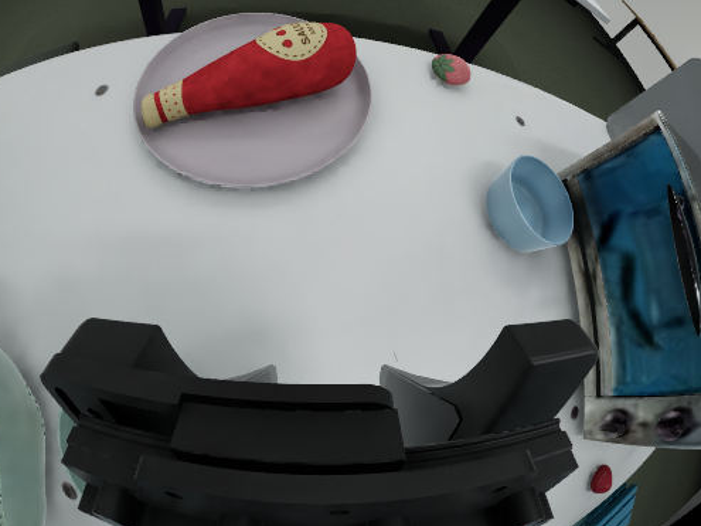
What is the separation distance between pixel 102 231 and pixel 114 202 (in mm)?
31

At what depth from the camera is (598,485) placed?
0.28 metres

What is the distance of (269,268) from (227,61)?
0.20m

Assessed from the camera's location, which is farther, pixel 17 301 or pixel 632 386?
pixel 632 386

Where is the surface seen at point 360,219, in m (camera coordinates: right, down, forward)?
(0.010, -0.042, 0.300)

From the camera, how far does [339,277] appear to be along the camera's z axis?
28.2cm

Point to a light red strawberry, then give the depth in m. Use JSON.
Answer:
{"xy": [456, 70], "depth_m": 0.357}

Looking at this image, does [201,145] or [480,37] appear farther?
[480,37]

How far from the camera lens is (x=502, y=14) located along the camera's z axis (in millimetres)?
852

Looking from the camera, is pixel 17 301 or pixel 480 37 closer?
pixel 17 301

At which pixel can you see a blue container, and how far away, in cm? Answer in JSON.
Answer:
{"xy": [527, 192], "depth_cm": 36.8}

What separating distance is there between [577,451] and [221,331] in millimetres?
481

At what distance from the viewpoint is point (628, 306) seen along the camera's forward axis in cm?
26.6

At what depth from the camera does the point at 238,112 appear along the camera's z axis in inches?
11.39

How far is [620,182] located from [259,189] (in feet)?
1.33

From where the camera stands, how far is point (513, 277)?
33.5cm

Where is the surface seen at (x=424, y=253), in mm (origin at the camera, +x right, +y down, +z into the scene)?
(73, -10, 310)

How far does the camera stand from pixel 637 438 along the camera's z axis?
0.22m

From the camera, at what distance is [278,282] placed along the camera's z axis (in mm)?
266
